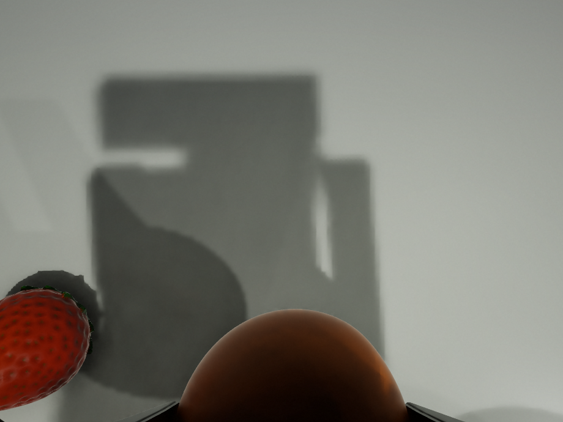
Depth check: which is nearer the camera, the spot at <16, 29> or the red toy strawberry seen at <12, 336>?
The red toy strawberry seen at <12, 336>.
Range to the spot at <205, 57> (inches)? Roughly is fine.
9 inches.
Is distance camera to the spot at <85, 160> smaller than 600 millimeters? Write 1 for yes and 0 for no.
1
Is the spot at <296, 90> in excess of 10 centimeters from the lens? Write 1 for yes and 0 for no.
1
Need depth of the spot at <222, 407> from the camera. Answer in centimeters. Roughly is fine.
13 centimeters.
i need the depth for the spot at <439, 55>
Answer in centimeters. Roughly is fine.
24 centimeters.
